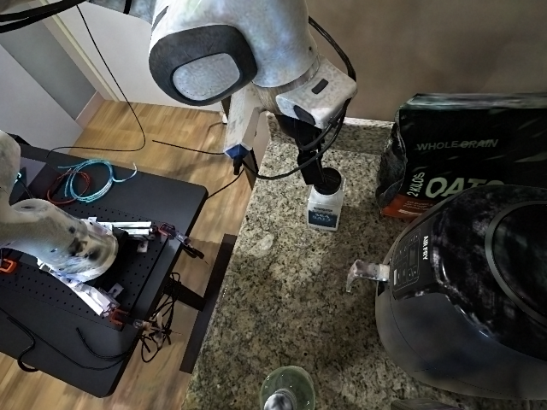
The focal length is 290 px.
**Question:** How much farther off is the sea salt container @ <319, 212> than the air fryer basket @ <367, 269>? Use a full sentence.
**Answer:** Compared with the air fryer basket @ <367, 269>, the sea salt container @ <319, 212> is farther from the lens by 142 mm.

**Question:** Compute the depth of the spot at pixel <455, 348> in camera coordinates. Use a full sentence.
**Answer:** Along the camera's viewing axis, the spot at pixel <455, 348> is 344 mm out.

**Question:** how far away is the spot at pixel <318, 325> from the camera in this shot
Use a full sentence.
**Answer:** The camera's distance to the spot at pixel <318, 325> comes out to 608 mm.

**Question:** What's the distance to the spot at pixel <444, 28> from the camera position? Use a full sentence.
**Answer:** The estimated depth of the spot at pixel <444, 28> from the camera is 498 mm.

**Question:** Say the depth of the spot at pixel <230, 342>. Use a full sentence.
**Answer:** The camera is separated from the spot at pixel <230, 342> by 610 mm.

**Question:** How far away from the viewer does the spot at pixel <380, 342> sit? Use a full sentence.
**Answer:** The estimated depth of the spot at pixel <380, 342> from the camera is 580 mm.

